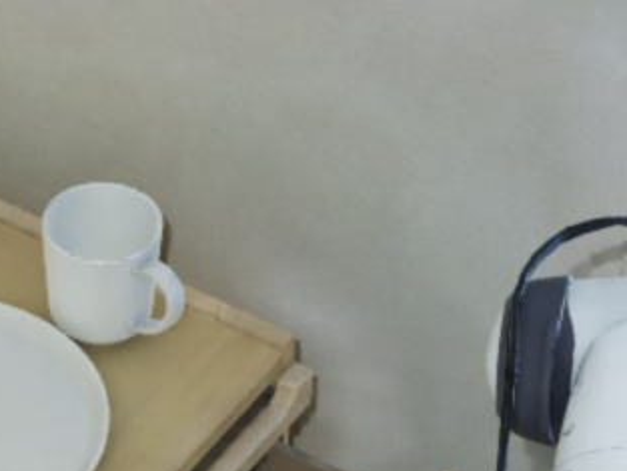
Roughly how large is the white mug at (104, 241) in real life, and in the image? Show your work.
Actual size: about 12.3 cm
Opposite edges: (93, 182), (124, 340)
Size in the image = sqrt((124 - 93)^2 + (340 - 182)^2) = 161 px
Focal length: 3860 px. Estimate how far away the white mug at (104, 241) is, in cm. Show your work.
Distance = focal length * actual size / size in the image = 3860 * 12.3 / 161 = 294.9 cm
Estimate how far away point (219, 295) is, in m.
3.164
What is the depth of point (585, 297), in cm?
231.6
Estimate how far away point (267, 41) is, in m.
2.952
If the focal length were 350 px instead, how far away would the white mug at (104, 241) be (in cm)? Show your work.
Distance = focal length * actual size / size in the image = 350 * 12.3 / 161 = 26.7 cm
